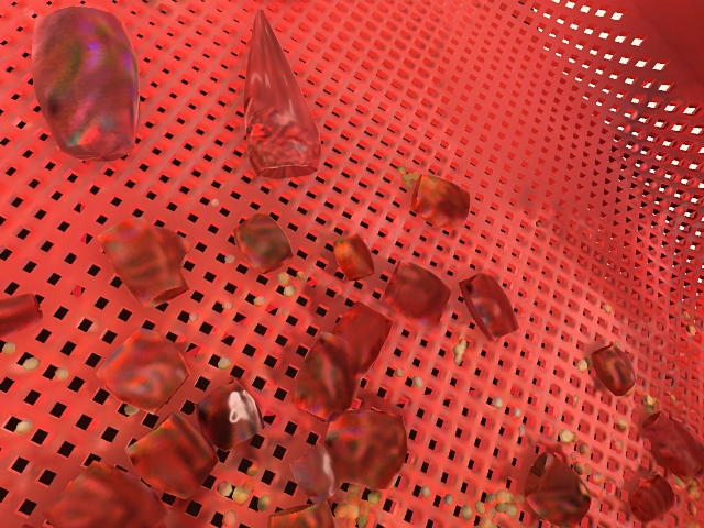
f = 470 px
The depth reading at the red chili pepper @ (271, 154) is 12.7 cm.
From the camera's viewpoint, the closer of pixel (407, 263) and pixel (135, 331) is pixel (135, 331).
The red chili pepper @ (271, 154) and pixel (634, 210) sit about 14.2 cm from each other.
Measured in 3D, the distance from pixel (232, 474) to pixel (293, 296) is 4.5 cm.
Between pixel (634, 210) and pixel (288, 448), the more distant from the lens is pixel (634, 210).
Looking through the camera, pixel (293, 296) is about 12.5 cm away.
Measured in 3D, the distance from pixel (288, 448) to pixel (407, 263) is 5.8 cm.
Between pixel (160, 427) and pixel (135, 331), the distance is 2.4 cm.
